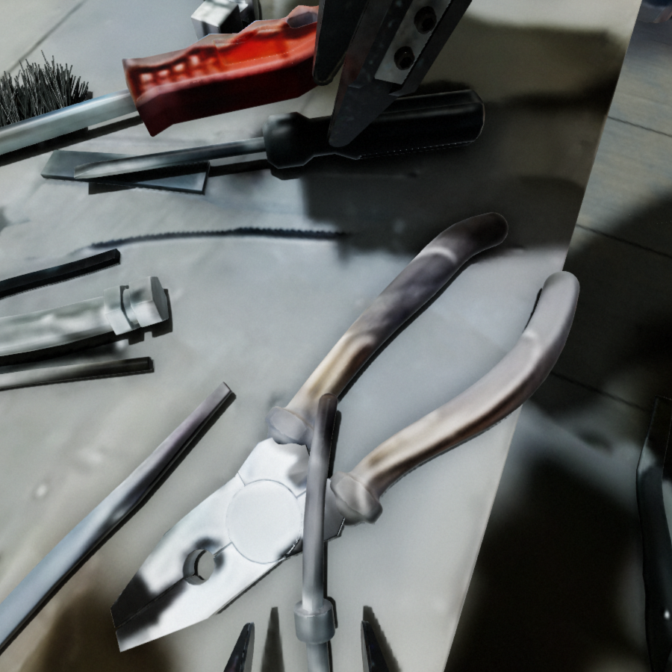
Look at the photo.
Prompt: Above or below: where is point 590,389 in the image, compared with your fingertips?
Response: In the image, point 590,389 is above the fingertips.

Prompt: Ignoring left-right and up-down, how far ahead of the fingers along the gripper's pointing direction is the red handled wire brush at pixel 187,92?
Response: That'd be 11.7 cm.

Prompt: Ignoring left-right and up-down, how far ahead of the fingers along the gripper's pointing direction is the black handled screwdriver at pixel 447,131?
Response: That'd be 10.6 cm.

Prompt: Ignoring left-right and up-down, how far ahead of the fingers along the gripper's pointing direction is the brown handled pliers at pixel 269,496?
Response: That'd be 2.7 cm.

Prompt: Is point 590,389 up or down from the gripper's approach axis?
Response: It's down.

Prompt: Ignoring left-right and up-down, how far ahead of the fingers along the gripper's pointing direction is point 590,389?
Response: That'd be 27.9 cm.

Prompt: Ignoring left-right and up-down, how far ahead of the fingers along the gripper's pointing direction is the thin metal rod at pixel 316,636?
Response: That'd be 0.6 cm.

